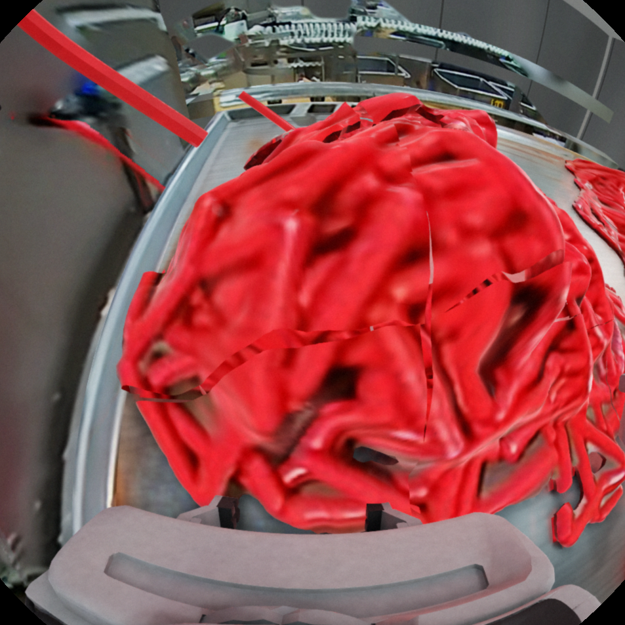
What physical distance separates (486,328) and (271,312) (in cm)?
9.2

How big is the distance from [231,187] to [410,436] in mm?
190

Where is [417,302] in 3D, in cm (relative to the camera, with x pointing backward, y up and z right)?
(-11.5, 0.4, 4.5)

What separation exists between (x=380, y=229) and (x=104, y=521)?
18.4cm

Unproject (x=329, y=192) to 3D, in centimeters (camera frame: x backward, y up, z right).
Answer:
(-12.0, 5.4, 0.8)

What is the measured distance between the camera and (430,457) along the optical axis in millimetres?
128

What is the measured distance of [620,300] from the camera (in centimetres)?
22.5

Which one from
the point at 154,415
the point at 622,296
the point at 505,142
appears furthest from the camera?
the point at 505,142

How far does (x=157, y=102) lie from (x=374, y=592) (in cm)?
23.7

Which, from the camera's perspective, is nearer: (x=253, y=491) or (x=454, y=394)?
(x=454, y=394)

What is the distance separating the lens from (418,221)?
0.347 feet

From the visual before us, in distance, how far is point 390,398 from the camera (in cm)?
12.2

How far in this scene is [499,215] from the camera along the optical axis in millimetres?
93

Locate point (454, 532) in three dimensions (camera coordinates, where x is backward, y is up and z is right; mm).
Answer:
(-89, -98, 63)

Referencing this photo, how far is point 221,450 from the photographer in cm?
15.6

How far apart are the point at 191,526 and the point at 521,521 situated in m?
0.222

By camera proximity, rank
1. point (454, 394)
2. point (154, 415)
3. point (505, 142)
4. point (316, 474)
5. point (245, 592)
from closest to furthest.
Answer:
point (245, 592) → point (454, 394) → point (316, 474) → point (154, 415) → point (505, 142)

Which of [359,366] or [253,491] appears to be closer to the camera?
[359,366]

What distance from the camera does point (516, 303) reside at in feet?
0.329

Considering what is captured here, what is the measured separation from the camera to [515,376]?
13.2 cm

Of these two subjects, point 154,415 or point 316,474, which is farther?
point 154,415

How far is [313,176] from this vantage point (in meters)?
0.118

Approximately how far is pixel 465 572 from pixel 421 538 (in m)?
0.028
